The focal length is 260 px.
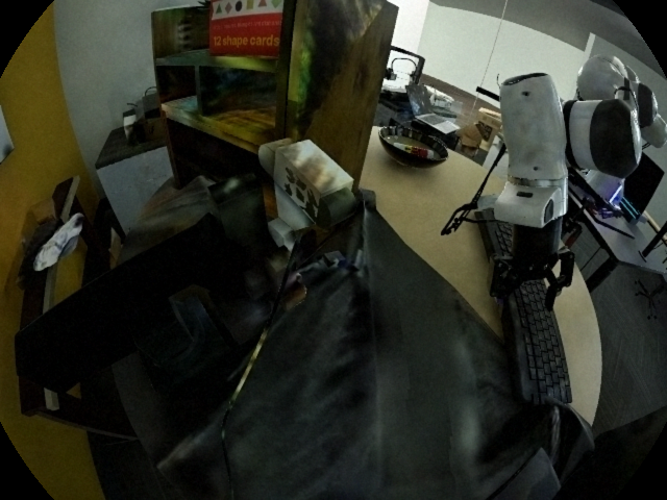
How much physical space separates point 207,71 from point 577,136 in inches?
18.22

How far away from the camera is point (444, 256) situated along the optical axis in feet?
1.396

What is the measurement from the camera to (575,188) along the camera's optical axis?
0.612m

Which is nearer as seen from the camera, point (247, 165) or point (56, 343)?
point (56, 343)

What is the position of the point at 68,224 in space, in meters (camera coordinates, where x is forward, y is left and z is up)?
(0.462, 0.767, 0.074)

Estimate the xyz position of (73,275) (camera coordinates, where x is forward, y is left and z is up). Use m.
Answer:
(0.794, 1.260, -0.124)

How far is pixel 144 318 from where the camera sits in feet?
0.574

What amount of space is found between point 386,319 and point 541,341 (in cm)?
26.4

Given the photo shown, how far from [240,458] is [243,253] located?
0.677 feet

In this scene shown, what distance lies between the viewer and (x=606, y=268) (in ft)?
2.914

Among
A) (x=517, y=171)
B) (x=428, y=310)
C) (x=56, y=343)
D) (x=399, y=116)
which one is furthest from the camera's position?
(x=399, y=116)

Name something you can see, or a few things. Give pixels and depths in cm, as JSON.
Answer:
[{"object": "bowl", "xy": [414, 161], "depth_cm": 57.2}, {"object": "laptop", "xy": [417, 106], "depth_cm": 154.6}]

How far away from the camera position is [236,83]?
0.929ft

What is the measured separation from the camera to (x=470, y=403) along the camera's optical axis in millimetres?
255

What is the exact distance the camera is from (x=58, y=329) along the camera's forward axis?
4.58 inches

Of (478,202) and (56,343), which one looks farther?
(478,202)

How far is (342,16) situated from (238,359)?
358 mm

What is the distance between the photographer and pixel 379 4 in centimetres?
18.3
